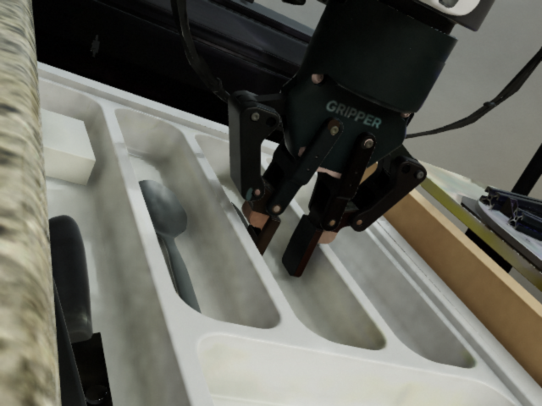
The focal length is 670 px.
From the viewpoint, the surface at column 151, row 170 is farther than the surface at column 441, row 342 by approximately 4.1 in.
From the viewpoint, the surface at column 422, row 348 is farther than the surface at column 123, row 302 by approximately 3.8 in.
From the viewpoint, the surface at column 49, row 106 is farther than the surface at column 102, row 387 by approximately 9.8 in.
